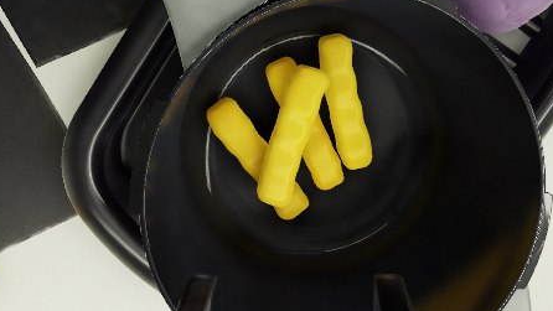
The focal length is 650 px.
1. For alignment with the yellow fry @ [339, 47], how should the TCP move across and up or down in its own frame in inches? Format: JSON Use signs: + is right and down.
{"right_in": 0.5, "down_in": -2.1}
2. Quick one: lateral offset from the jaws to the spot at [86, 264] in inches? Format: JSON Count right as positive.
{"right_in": -3.5}
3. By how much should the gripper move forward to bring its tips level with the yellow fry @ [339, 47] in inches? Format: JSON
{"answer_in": 3.7}
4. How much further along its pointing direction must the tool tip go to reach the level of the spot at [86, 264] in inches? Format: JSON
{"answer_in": 3.8}
